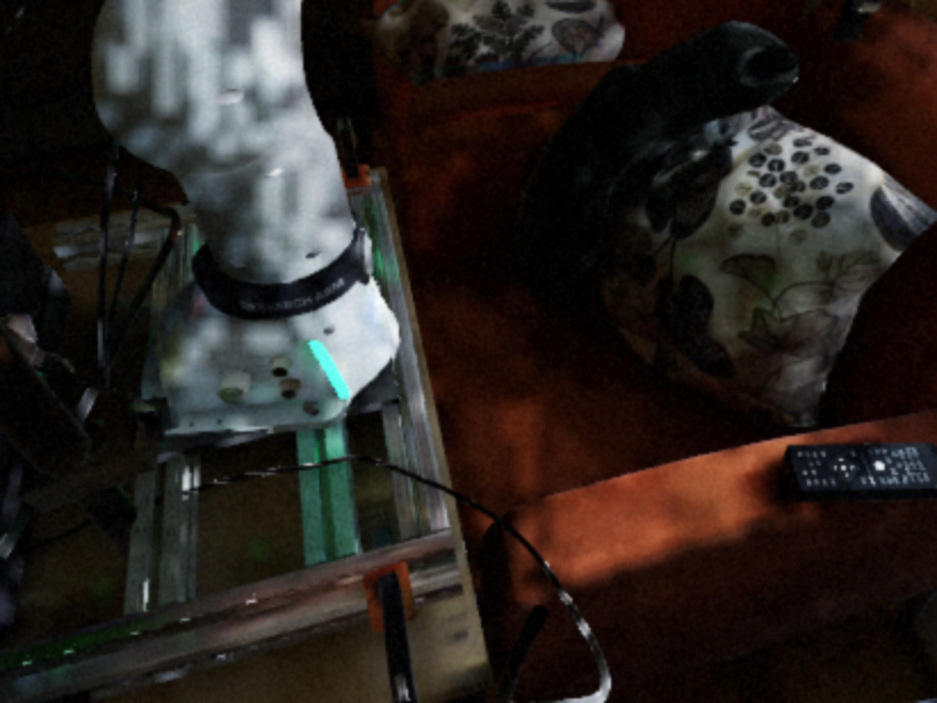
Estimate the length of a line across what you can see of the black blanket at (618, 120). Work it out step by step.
Physical size ≈ 14.1 cm
Edges: (592, 88), (663, 173)
Size in pixels = √((663 − 592)² + (173 − 88)²) = 111 px
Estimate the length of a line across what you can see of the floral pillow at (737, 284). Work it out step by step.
Physical size ≈ 37.9 cm
Edges: (679, 382), (827, 136)
Size in pixels = √((827 − 679)² + (382 − 136)²) = 287 px
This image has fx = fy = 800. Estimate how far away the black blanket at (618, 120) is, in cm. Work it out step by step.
Depth = focal length × physical size ÷ size in pixels = 800 × 14.1 ÷ 111 = 101.6 cm
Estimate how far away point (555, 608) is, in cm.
76.5
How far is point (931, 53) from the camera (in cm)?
102.6
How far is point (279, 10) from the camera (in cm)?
47.9
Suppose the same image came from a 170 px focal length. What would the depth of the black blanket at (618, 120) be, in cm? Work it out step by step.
Depth = focal length × physical size ÷ size in pixels = 170 × 14.1 ÷ 111 = 21.6 cm
